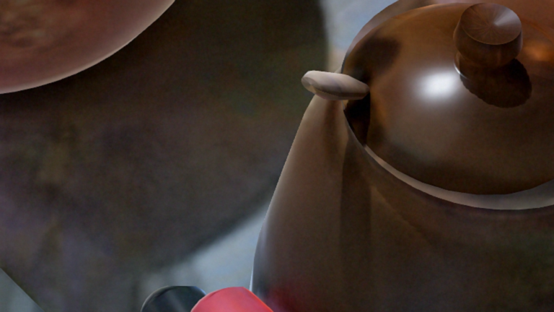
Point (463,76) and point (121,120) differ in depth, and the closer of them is point (463,76).
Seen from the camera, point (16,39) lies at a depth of 55.7 centimetres.
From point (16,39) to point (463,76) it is 15.6 centimetres.
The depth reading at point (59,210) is 57.8 centimetres.
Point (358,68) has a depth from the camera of 47.7 centimetres.
